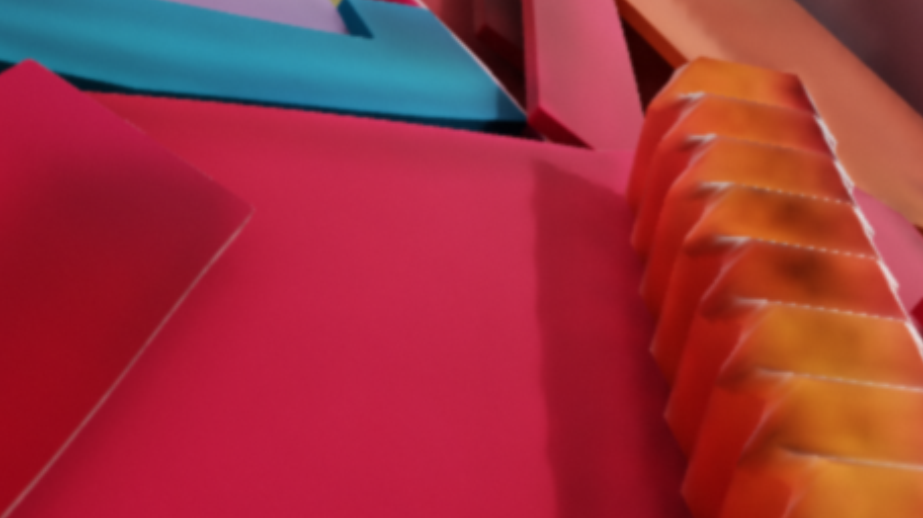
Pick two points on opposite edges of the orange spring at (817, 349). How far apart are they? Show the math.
True span ≈ 1.6 cm
Edge pixels: (666, 418), (904, 310)
Span in pixels = √((904 - 666)² + (418 - 310)²) = 261 px
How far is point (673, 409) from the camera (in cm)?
10.2
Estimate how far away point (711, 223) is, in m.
0.107
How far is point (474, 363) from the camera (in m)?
0.097
